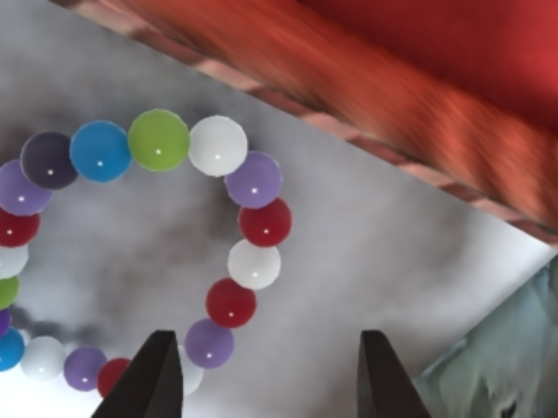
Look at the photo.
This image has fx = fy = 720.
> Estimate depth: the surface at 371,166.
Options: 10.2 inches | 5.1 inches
5.1 inches
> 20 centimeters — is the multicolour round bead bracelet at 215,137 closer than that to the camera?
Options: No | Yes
Yes
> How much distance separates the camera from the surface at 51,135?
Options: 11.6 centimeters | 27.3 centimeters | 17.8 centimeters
11.6 centimeters
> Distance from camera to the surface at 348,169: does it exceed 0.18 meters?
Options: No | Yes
No
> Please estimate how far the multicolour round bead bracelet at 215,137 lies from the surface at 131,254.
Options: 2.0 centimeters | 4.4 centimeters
4.4 centimeters
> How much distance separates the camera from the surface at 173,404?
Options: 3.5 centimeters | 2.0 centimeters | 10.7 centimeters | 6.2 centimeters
10.7 centimeters
